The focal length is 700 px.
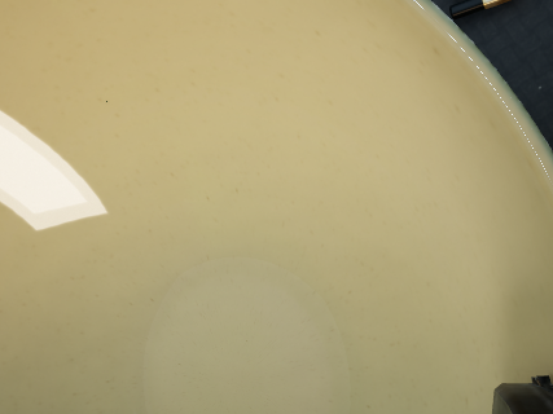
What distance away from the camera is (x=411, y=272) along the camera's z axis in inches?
6.43

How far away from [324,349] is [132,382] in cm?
6.8

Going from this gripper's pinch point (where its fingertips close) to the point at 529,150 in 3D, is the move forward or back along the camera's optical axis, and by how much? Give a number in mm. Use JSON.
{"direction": "back", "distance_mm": 18}

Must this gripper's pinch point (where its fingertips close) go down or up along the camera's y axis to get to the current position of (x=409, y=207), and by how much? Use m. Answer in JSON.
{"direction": "up", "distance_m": 0.036}

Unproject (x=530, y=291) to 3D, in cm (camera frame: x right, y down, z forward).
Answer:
(4.2, 1.4, 11.6)

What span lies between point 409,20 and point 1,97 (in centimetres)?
12.8

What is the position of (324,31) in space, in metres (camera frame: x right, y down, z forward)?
(0.010, -0.035, 0.141)

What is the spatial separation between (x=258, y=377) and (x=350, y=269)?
45 mm

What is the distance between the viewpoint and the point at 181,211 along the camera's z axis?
8.37 inches

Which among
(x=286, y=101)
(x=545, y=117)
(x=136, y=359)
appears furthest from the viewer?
(x=545, y=117)

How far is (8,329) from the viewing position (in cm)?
22.2

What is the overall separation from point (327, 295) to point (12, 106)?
0.338 feet

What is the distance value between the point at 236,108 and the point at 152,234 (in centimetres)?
5.7

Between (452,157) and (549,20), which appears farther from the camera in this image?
(549,20)

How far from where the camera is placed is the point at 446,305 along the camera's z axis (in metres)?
0.15

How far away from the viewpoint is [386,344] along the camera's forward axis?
0.582 ft

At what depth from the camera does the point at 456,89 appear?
0.372 feet

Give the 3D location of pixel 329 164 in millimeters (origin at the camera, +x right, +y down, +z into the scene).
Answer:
(13, -11, 174)

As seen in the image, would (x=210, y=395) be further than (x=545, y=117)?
No

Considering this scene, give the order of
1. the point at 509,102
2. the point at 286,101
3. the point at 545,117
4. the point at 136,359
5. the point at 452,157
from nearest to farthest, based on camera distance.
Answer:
the point at 509,102, the point at 452,157, the point at 286,101, the point at 136,359, the point at 545,117

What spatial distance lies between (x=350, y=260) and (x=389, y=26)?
0.253ft

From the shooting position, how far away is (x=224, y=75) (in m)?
0.18

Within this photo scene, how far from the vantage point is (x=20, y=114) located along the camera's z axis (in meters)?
0.20

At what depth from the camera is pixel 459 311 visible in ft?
0.48

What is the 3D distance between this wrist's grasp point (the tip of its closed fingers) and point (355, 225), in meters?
0.07

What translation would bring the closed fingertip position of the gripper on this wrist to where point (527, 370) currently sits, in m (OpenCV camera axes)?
(-0.002, -0.007, 0.004)
